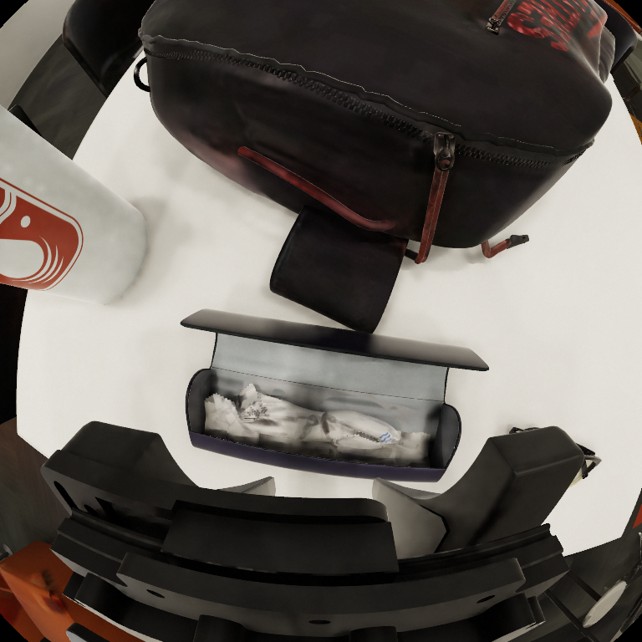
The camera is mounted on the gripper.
Can you tell me whether pixel (242, 102) or pixel (201, 382) is closer to the camera? pixel (242, 102)
Can you tell me whether pixel (542, 282) or pixel (82, 206) is closer to the camera? pixel (82, 206)
Tell me the distance from the camera to the spectacle case near (394, 364). Measure in centimeters. Digits only. 19.5
Checking: how far is pixel (298, 315) from my camera right now in centimeters? Digits only. 20.2
Pixel (578, 258) is how far from the camera in centimeters? Digits only. 20.0
Let me know the depth of pixel (226, 402). Measure in centimeters. Digits only. 18.1
Compute the norm of the vector from pixel (298, 315) to the spectacle case near (394, 364). Measure in centimeters. Digits only. 7.2
